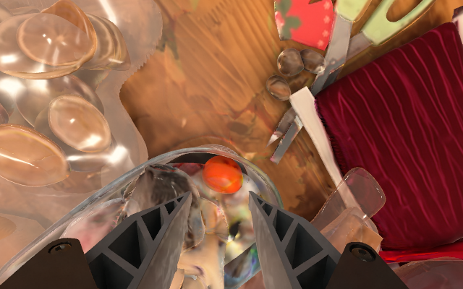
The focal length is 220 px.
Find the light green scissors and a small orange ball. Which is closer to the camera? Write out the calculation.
Light green scissors: pixel (350, 11), depth ~ 18.8 cm
Small orange ball: pixel (221, 174), depth ~ 15.0 cm
Comparison: 15.0 < 18.8
Closer: small orange ball
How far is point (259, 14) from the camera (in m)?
0.193
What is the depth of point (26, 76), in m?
0.139
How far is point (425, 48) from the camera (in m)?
0.180
